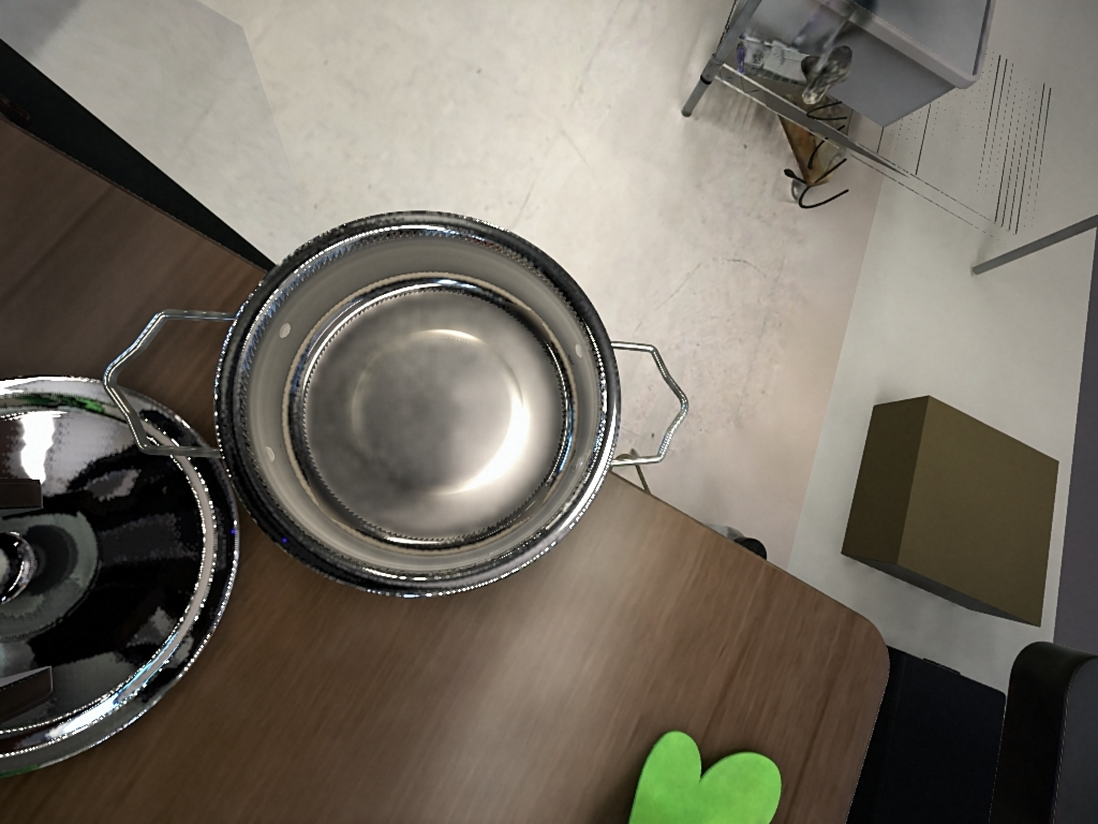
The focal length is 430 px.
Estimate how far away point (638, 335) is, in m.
0.952
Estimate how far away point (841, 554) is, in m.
0.973
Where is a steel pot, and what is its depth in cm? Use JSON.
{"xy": [433, 390], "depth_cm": 14.0}
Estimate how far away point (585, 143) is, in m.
1.000
